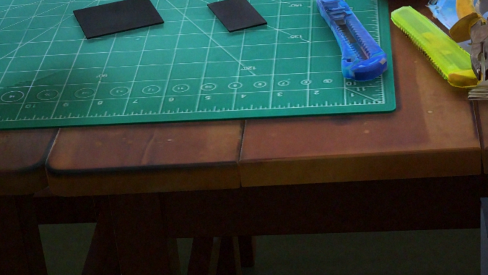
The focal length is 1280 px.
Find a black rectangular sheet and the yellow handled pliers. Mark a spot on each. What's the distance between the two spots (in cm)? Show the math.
Black rectangular sheet: at (133, 10), depth ~ 103.6 cm
Yellow handled pliers: at (476, 31), depth ~ 89.8 cm
Gap across the image ~ 25.0 cm
Depth gap = 103.6 - 89.8 = 13.8 cm
Straight-line distance = sqrt(gap across the image**2 + depth gap**2) = sqrt(25.0**2 + 13.8**2) = 28.6 cm
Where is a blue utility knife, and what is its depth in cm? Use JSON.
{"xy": [348, 35], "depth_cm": 94.5}
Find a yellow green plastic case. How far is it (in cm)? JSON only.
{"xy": [434, 52], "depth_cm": 90.5}
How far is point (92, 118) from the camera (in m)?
0.886
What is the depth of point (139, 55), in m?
0.967
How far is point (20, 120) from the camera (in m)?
0.894
